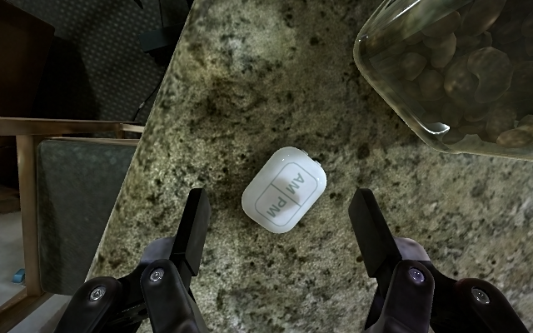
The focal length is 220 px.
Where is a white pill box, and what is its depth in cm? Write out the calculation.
Location: (276, 206)
Edge pixels: (257, 222), (310, 158)
Span in the image = sqrt((310 - 257)^2 + (222 - 158)^2) = 83 px
Actual span ≈ 5.8 cm
Depth = focal length * actual span / span in the image = 220 * 5.8 / 83 = 15.4 cm
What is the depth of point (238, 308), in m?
0.18
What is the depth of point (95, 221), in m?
0.48
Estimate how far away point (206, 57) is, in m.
0.15
